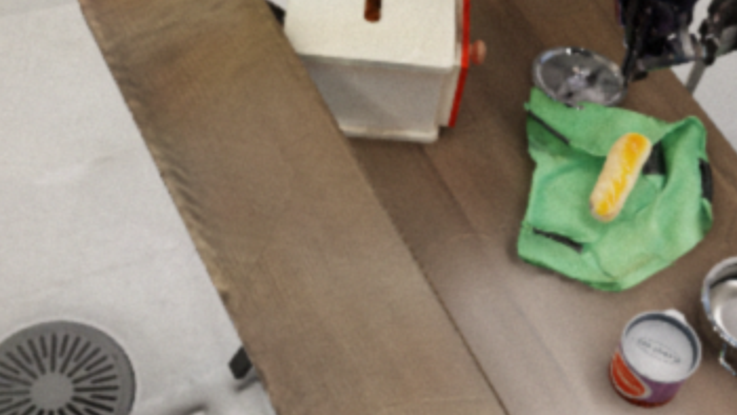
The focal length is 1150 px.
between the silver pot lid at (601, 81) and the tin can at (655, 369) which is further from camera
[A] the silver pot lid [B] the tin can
[A] the silver pot lid

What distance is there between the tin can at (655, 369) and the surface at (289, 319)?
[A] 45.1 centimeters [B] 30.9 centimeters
[B] 30.9 centimeters

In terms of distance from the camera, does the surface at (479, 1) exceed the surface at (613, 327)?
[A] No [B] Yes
[B] Yes

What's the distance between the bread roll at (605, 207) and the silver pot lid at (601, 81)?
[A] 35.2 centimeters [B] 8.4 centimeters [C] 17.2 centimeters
[C] 17.2 centimeters

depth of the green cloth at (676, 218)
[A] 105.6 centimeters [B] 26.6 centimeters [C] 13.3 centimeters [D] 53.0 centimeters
[A] 105.6 centimeters

